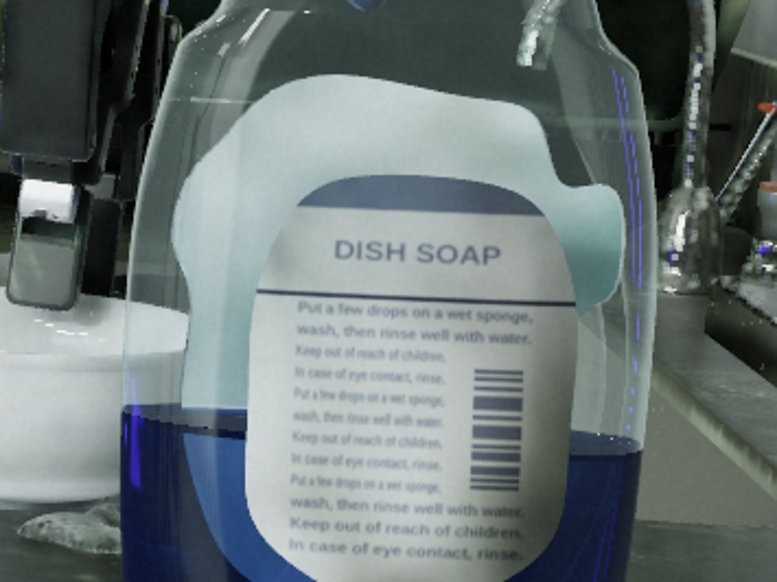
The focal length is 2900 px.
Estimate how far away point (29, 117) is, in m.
0.852
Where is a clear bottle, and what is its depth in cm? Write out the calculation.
Location: (287, 491)
Edges: (129, 245), (656, 286)
Span in the image = sqrt((656 - 129)**2 + (286 - 245)**2) = 529 px
True span ~ 10.6 cm
Depth = focal length * true span / span in the image = 2900 * 10.6 / 529 = 58.1 cm
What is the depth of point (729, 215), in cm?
137.6
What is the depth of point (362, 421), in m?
0.574
